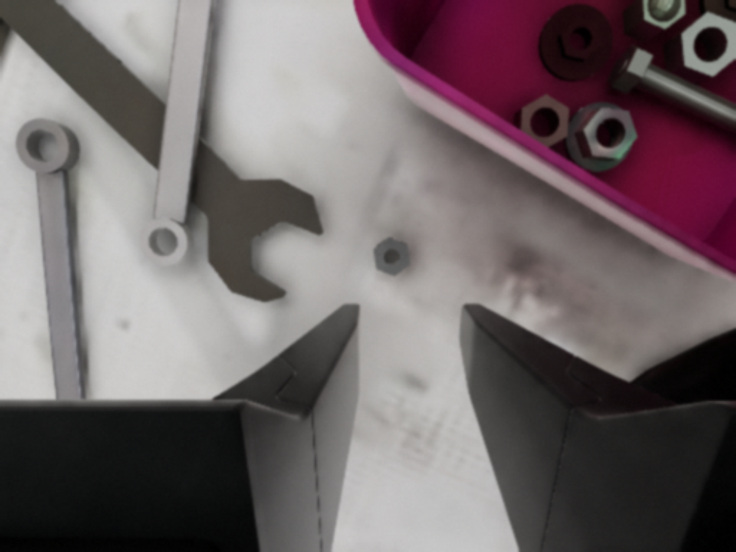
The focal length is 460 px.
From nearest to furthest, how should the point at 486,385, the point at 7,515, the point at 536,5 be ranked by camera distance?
the point at 7,515, the point at 486,385, the point at 536,5

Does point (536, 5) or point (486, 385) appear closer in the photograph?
point (486, 385)

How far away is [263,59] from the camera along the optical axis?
0.500 ft

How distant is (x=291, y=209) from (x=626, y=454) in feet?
0.409

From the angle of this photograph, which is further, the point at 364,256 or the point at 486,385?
the point at 364,256

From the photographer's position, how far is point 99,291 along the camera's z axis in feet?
0.536

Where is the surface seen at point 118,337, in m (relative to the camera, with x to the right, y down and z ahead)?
(-0.091, 0.022, 0.166)

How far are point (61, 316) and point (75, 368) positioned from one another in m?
0.019

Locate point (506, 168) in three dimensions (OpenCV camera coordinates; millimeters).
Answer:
(47, -37, 156)

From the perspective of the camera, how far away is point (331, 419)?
7.3 cm

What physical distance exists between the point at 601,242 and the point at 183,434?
6.19 inches

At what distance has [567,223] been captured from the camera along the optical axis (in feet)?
0.519

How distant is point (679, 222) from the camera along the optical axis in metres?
0.155

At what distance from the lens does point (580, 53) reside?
0.144 m

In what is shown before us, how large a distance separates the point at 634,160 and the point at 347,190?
97mm

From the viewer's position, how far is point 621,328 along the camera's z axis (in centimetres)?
16.3

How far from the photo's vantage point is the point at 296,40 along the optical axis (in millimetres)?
152
